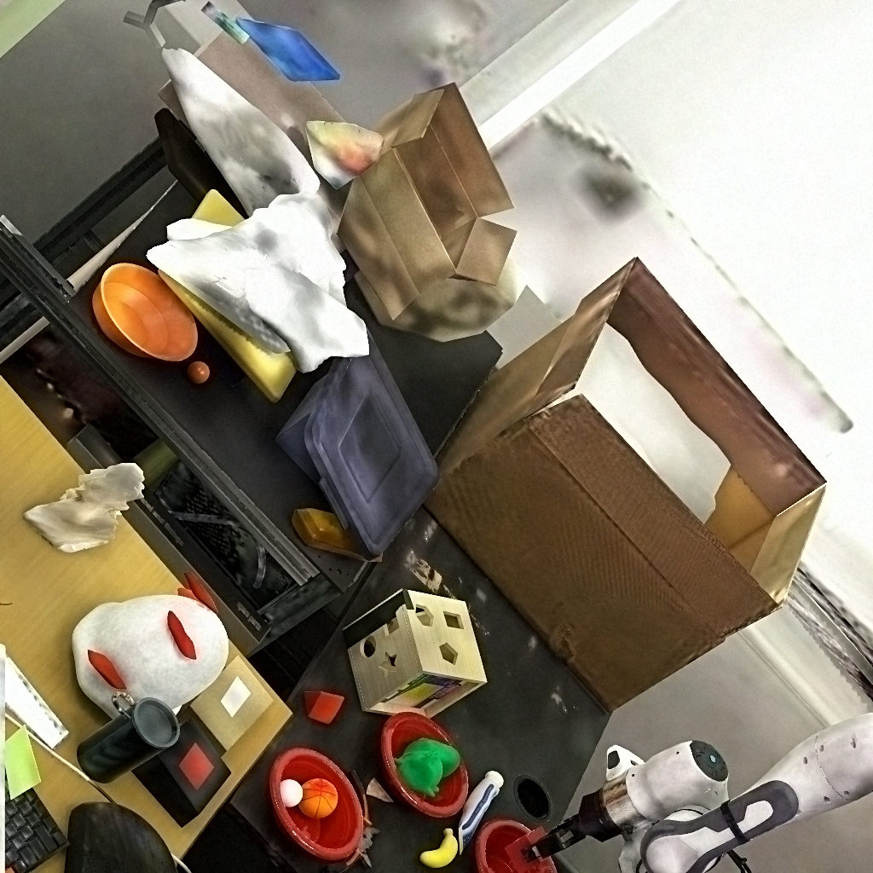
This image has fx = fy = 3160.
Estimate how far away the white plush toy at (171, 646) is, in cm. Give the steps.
True span ≈ 21.6 cm
Edges: (78, 683), (223, 626)
Apparent span = √((223 − 78)² + (683 − 626)²) = 156 px
Distance = focal length × true span ÷ apparent span = 3160 × 21.6 ÷ 156 = 437.5 cm
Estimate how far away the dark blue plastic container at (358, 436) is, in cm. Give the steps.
True span ≈ 26.9 cm
Edges: (327, 374), (404, 526)
Apparent span = √((404 − 327)² + (526 − 374)²) = 170 px
Distance = focal length × true span ÷ apparent span = 3160 × 26.9 ÷ 170 = 500.0 cm
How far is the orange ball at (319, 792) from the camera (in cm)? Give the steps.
True span ≈ 5.8 cm
Edges: (315, 818), (322, 779)
Apparent span = √((322 − 315)² + (818 − 779)²) = 40 px
Distance = focal length × true span ÷ apparent span = 3160 × 5.8 ÷ 40 = 458.2 cm
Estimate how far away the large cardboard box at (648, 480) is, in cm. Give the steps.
True span ≈ 57.9 cm
Edges: (506, 600), (753, 393)
Apparent span = √((753 − 506)² + (600 − 393)²) = 322 px
Distance = focal length × true span ÷ apparent span = 3160 × 57.9 ÷ 322 = 568.2 cm
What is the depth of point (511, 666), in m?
5.208
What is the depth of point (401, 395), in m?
5.124
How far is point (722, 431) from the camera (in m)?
5.490
